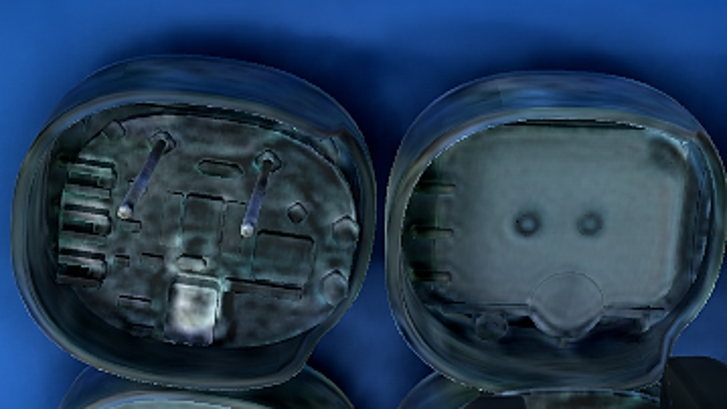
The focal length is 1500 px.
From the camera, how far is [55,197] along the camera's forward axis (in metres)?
0.124

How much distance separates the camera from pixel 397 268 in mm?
118

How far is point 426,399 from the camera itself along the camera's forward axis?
5.08 inches

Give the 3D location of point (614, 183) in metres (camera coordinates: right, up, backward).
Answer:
(0.021, 0.002, -0.122)

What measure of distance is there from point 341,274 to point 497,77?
0.021 metres

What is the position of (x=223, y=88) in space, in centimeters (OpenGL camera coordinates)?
(-1.1, 0.9, -11.4)

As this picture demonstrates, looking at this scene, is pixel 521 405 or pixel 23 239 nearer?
pixel 521 405

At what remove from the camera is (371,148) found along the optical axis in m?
0.127

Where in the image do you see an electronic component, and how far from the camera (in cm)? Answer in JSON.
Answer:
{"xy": [211, 256], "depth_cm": 12.3}

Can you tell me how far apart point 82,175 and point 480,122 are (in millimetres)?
33

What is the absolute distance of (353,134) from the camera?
0.120m

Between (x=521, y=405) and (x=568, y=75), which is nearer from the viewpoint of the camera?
(x=521, y=405)

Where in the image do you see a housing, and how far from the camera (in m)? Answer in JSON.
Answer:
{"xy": [541, 231], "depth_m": 0.124}

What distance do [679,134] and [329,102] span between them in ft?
0.092

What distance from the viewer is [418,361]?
135 mm

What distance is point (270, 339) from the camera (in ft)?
0.416

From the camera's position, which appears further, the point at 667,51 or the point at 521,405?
the point at 667,51

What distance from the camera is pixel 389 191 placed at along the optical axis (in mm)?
120

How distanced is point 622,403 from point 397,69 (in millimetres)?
36
